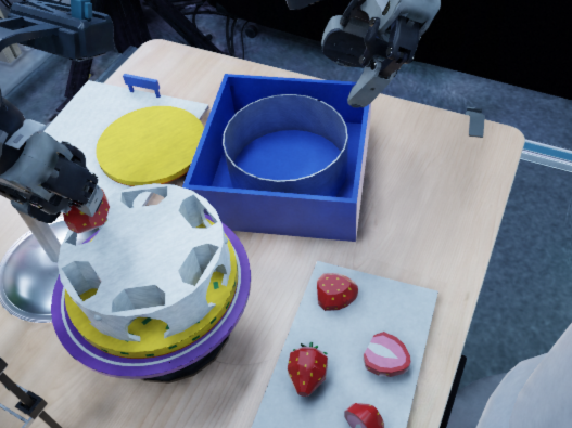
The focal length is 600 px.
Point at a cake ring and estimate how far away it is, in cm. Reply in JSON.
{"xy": [280, 108], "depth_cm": 76.8}
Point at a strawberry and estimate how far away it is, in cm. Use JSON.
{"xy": [388, 362], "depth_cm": 56.4}
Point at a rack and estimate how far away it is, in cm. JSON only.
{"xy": [40, 406], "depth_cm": 49.3}
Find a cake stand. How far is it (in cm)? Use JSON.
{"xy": [203, 351], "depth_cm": 51.3}
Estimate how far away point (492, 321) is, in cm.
129.8
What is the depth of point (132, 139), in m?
0.77
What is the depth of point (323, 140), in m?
0.79
